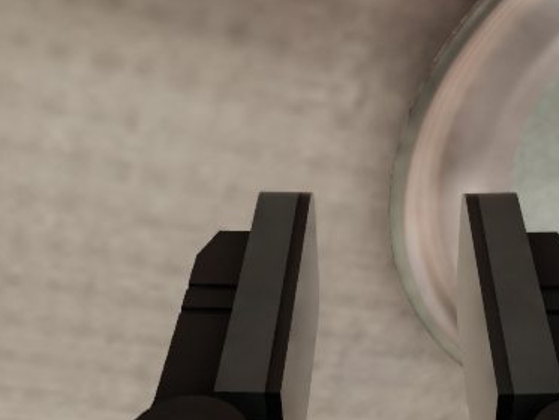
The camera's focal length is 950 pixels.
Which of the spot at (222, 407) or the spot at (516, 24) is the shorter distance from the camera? The spot at (222, 407)
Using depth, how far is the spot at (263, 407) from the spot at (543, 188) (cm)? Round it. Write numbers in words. Twelve centimetres
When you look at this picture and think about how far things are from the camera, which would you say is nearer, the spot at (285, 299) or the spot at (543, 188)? The spot at (285, 299)
